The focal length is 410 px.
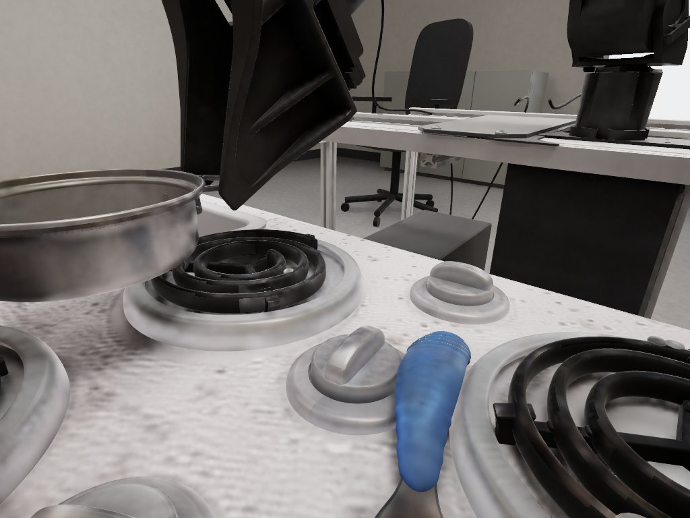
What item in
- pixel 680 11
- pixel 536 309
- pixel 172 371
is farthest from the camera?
pixel 680 11

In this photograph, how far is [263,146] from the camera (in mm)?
197

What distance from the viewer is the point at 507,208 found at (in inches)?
16.83

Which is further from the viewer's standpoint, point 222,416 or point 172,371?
point 172,371

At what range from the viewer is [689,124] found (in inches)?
24.77

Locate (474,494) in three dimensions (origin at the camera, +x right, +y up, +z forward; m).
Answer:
(0.036, -0.065, 0.114)

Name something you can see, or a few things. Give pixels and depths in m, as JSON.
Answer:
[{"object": "silver metal pot", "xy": [40, 233], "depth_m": 0.125}, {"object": "stove knob", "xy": [476, 283], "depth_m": 0.218}, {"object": "blue fork", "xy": [447, 354], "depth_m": 0.151}]

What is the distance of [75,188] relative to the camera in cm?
20.3

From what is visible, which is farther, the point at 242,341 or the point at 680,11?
the point at 680,11

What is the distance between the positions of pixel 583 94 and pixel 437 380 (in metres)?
0.39

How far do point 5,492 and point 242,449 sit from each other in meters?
0.06

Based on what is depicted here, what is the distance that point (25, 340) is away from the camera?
16.4 cm

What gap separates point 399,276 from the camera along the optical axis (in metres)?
0.26

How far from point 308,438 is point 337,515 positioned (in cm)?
2.9

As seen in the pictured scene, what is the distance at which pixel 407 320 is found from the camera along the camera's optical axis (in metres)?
0.21

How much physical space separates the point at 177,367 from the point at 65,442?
0.148 ft

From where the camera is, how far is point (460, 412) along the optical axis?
136mm

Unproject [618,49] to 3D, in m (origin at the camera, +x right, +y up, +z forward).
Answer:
(0.242, 0.185, 0.362)
